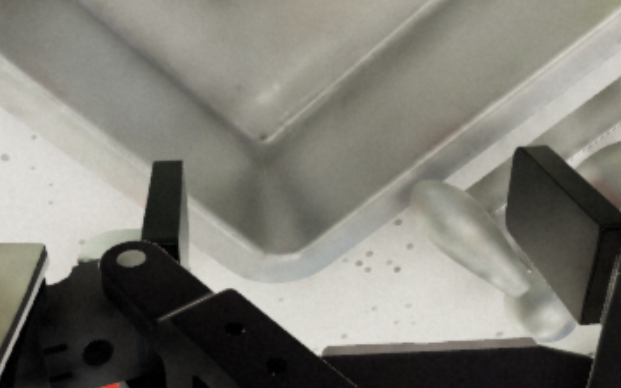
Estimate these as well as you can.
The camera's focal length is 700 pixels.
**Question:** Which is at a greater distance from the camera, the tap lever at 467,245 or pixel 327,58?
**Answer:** pixel 327,58

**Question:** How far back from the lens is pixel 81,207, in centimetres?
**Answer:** 25.3

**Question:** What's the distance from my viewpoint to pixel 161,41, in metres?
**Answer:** 0.288

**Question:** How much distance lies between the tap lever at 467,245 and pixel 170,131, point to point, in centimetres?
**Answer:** 11.8

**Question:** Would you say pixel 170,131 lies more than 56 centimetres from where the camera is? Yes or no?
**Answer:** No

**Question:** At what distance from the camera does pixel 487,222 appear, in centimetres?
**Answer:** 24.8

